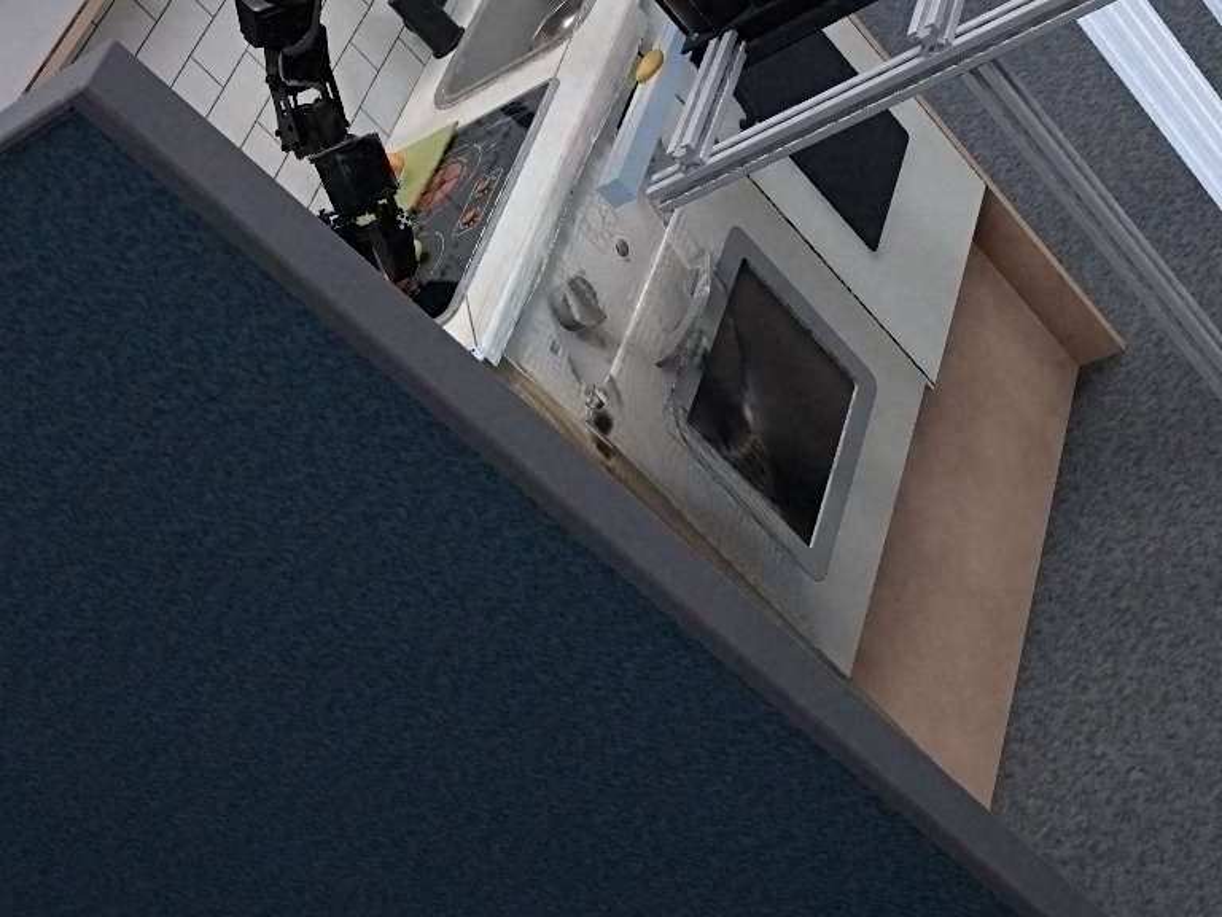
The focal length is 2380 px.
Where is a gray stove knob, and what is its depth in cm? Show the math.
Pixel: (578, 301)
Opposite edges: (564, 282), (587, 327)
Apparent size = √((587 − 564)² + (327 − 282)²) = 51 px
Physical size ≈ 3.6 cm
Depth = focal length × physical size ÷ apparent size = 2380 × 3.6 ÷ 51 = 168.0 cm
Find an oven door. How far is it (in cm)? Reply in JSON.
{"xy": [782, 460], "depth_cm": 185.8}
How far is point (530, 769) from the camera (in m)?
1.67
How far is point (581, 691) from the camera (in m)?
1.58
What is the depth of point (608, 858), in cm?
174.7
